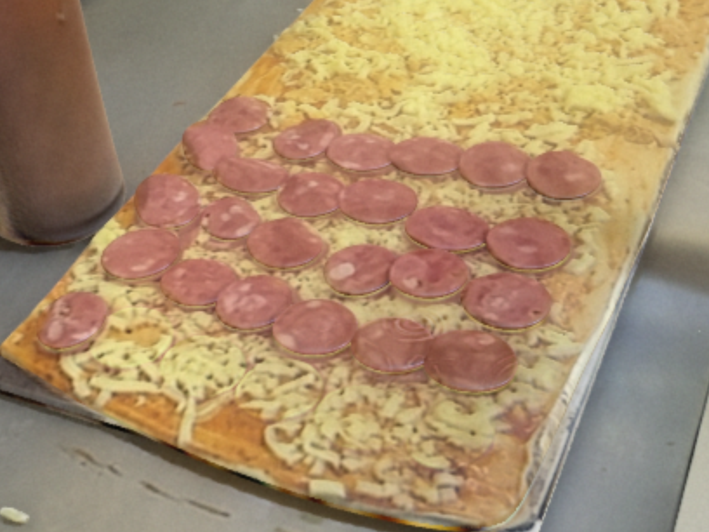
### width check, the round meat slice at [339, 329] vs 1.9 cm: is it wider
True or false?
true

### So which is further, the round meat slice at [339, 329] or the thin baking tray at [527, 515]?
round meat slice

